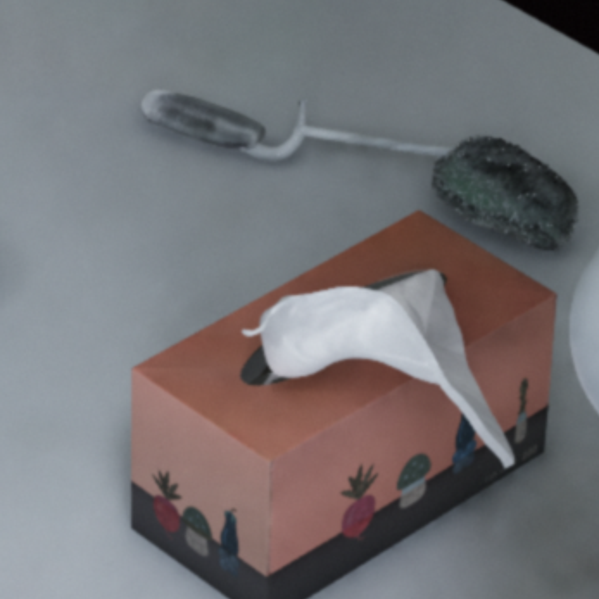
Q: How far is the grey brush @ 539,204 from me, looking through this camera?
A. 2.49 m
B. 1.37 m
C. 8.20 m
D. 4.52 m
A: A
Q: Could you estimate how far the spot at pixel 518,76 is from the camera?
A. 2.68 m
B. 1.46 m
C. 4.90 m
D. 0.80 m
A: A
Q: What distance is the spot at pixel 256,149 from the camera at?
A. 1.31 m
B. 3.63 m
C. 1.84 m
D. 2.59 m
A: D
